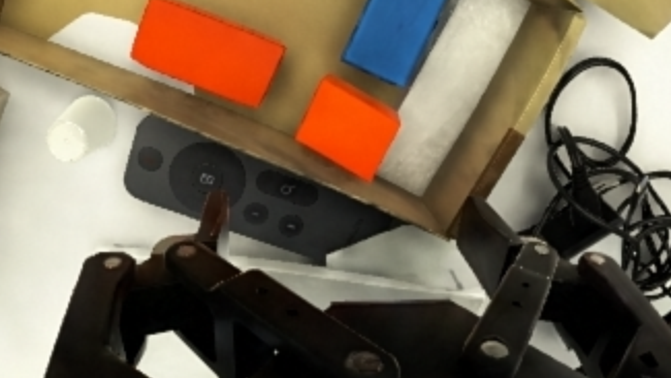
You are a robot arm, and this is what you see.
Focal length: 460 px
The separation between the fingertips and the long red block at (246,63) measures 7 cm.
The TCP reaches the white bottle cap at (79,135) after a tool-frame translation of 11 cm to the left, 2 cm up and 3 cm forward.
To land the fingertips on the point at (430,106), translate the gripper 5 cm to the right, 3 cm up and 5 cm forward.
